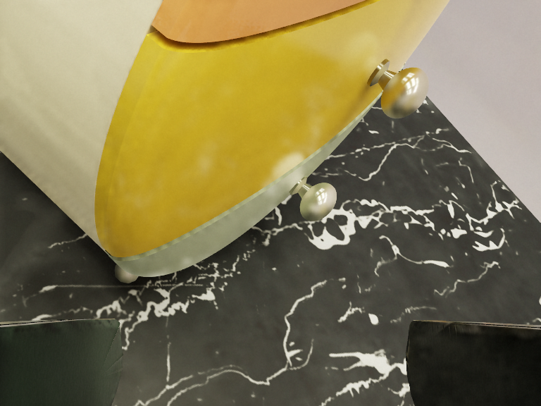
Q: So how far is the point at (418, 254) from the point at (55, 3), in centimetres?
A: Approx. 28.3 centimeters.
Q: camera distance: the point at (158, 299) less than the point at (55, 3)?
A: Nope.
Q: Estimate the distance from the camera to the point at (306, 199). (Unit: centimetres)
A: Approx. 25.6 centimeters.
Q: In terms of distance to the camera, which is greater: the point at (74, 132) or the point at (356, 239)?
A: The point at (356, 239).
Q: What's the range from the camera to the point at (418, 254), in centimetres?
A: Approx. 34.7 centimeters.
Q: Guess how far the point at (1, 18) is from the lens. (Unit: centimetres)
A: Approx. 12.8 centimeters.
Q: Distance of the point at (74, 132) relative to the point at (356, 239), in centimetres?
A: Approx. 23.4 centimeters.
